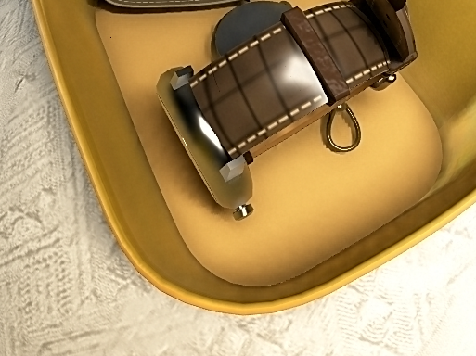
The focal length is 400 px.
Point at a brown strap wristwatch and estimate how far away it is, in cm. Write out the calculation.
Location: (276, 84)
Edges: (187, 153), (414, 39)
Apparent size = √((414 − 187)² + (153 − 39)²) = 254 px
Physical size ≈ 5.4 cm
Distance = focal length × physical size / apparent size = 400 × 5.4 / 254 = 8.5 cm
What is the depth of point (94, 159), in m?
0.085
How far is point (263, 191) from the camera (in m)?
0.127
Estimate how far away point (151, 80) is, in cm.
14.4
